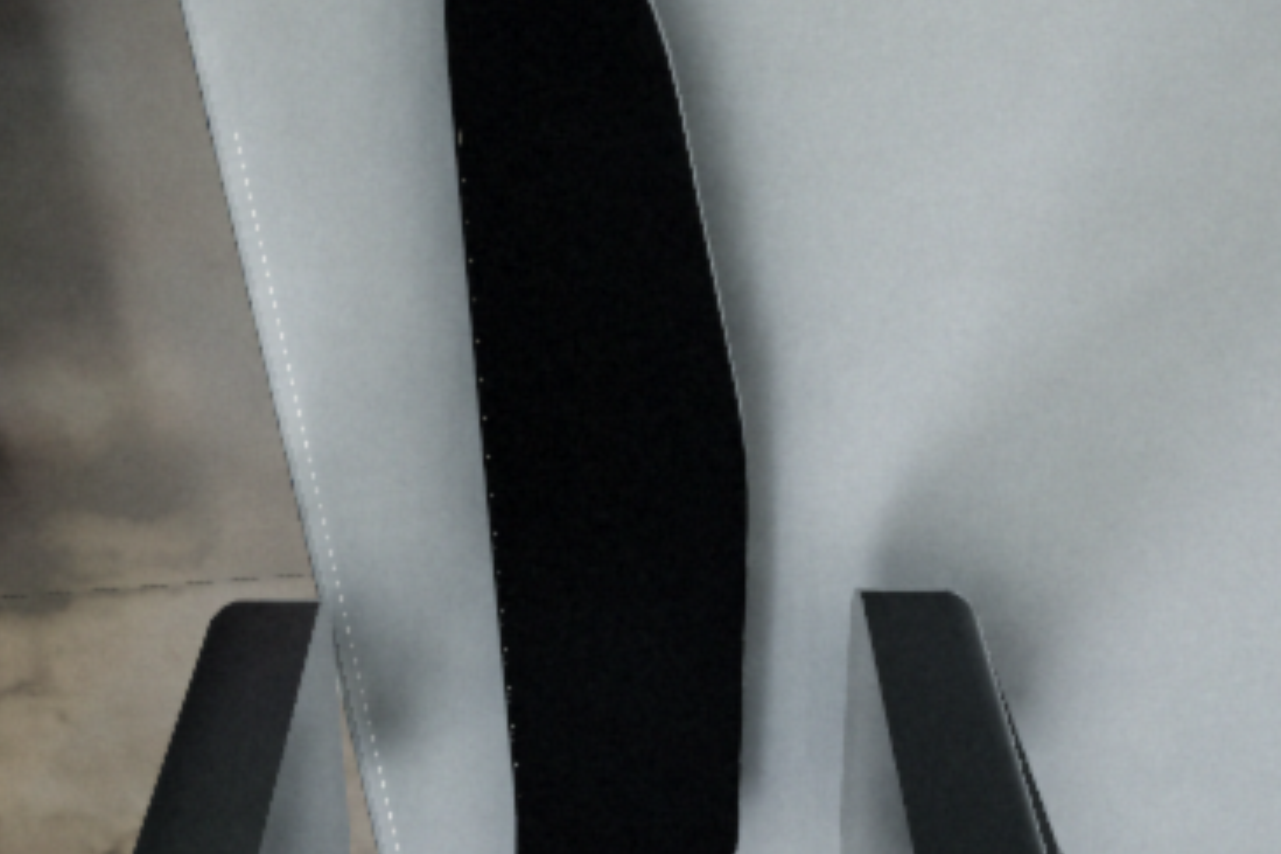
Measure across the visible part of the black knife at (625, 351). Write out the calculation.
Real size ≈ 1.3 cm
Endpoints: (473, 363), (727, 344)
Size in the image = √((727 − 473)² + (363 − 344)²) = 255 px
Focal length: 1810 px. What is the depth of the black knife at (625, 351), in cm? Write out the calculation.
Depth = focal length × real size / size in the image = 1810 × 1.3 / 255 = 9.2 cm
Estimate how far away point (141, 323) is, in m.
1.075
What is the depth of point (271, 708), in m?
0.091
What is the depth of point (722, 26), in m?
0.091
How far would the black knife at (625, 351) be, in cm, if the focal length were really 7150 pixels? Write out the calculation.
Depth = focal length × real size / size in the image = 7150 × 1.3 / 255 = 36.5 cm
